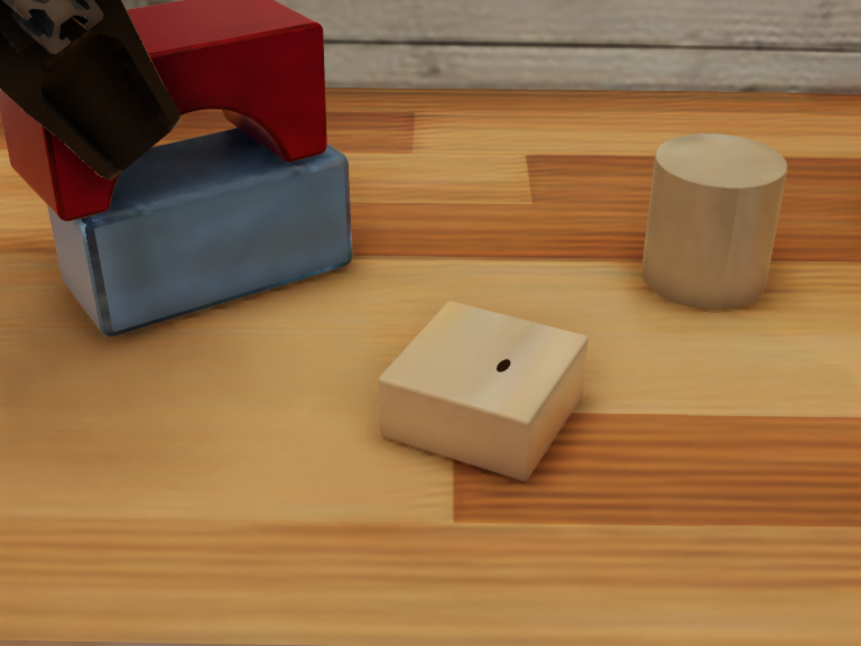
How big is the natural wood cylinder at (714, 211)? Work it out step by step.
True size ≈ 3.9 cm
Edges: (703, 308), (724, 134)
Apparent size = √((724 - 703)² + (308 - 134)²) = 175 px
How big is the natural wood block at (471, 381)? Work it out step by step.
True size ≈ 3.4 cm
Edges: (397, 358), (570, 413)
Apparent size = √((570 - 397)² + (413 - 358)²) = 182 px
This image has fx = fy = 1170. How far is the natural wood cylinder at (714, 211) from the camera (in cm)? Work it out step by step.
Depth = focal length · true size / apparent size = 1170 · 3.9 / 175 = 26.1 cm
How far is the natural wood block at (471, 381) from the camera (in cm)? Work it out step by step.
Depth = focal length · true size / apparent size = 1170 · 3.4 / 182 = 21.9 cm
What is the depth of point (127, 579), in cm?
18.5
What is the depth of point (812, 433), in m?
0.22
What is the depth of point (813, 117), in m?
0.35
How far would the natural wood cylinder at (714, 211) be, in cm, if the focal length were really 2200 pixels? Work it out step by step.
Depth = focal length · true size / apparent size = 2200 · 3.9 / 175 = 49.0 cm
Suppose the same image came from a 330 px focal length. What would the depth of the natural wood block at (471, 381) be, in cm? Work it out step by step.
Depth = focal length · true size / apparent size = 330 · 3.4 / 182 = 6.2 cm
